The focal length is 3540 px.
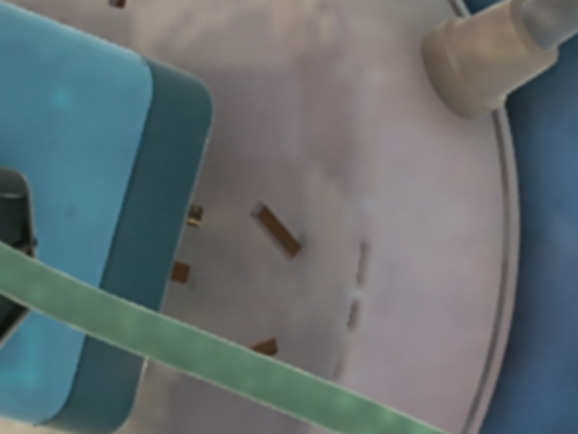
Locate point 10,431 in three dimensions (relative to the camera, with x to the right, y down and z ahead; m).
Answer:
(-0.031, 0.024, 0.396)

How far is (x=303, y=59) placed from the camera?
379mm

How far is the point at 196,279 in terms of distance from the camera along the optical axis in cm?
38.3

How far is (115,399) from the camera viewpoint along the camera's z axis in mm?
365

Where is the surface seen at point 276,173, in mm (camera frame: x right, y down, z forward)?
(-1, -5, 378)

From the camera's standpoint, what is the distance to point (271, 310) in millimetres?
376

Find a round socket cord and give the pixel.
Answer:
[554, 4]

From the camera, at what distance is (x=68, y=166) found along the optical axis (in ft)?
1.159

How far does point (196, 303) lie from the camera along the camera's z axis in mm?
383

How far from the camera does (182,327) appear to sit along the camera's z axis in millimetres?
292

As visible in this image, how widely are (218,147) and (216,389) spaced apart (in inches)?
1.04

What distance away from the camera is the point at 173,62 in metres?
0.389
